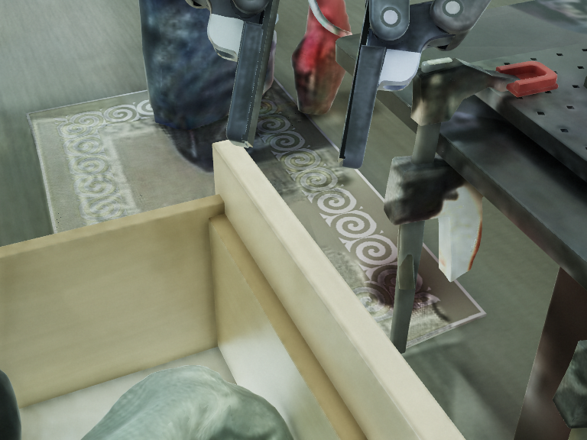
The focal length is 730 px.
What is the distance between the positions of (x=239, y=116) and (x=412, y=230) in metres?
0.363

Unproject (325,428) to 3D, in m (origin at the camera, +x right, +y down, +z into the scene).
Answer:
(0.017, 0.111, 0.388)

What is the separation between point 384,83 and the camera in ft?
0.764

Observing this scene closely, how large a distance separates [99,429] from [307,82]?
1.597m

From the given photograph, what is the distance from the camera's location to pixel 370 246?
5.029 ft

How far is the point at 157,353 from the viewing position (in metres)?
0.573

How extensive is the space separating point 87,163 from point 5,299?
1376 millimetres

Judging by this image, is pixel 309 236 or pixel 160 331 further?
pixel 160 331

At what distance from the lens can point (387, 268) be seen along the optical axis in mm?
1475

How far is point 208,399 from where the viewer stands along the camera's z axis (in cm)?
39.3

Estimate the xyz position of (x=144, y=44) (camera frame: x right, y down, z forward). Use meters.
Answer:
(-0.375, -0.442, 1.839)

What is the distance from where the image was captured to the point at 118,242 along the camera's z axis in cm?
49.8

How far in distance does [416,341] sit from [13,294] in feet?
3.081

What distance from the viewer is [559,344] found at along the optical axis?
0.561m

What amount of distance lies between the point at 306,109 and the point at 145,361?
57.49 inches

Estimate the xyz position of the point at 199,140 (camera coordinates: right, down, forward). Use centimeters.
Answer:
(-24.5, -20.7, 189.1)

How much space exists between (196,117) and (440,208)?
1.431 m

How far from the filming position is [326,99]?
1948mm

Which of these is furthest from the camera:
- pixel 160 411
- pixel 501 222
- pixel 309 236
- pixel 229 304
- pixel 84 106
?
pixel 84 106

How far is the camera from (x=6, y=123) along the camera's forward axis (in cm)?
199.6

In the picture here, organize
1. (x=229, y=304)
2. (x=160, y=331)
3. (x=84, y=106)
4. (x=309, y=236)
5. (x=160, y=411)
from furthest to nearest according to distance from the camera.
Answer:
(x=84, y=106)
(x=160, y=331)
(x=229, y=304)
(x=309, y=236)
(x=160, y=411)

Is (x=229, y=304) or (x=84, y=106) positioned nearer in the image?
(x=229, y=304)

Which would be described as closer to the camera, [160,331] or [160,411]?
[160,411]
